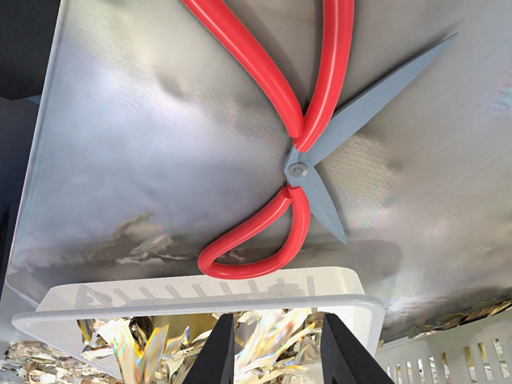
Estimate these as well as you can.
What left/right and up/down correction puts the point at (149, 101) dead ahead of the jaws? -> That's 48 mm to the left and 46 mm up.
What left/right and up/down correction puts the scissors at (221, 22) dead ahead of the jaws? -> You'd go 17 mm to the left and 75 mm up.
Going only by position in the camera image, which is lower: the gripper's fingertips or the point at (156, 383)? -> The point at (156, 383) is lower in the camera image.
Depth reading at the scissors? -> Depth: 107 mm.
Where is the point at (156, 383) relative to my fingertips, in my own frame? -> Go 85 mm to the left, 184 mm down and 108 mm forward.
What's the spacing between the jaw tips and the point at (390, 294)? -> The gap is 204 mm.
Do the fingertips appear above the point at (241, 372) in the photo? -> Yes.
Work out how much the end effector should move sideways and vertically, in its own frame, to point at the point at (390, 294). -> To center the point at (390, 294) on the tool axis, the gripper moves 97 mm to the right and 117 mm down.
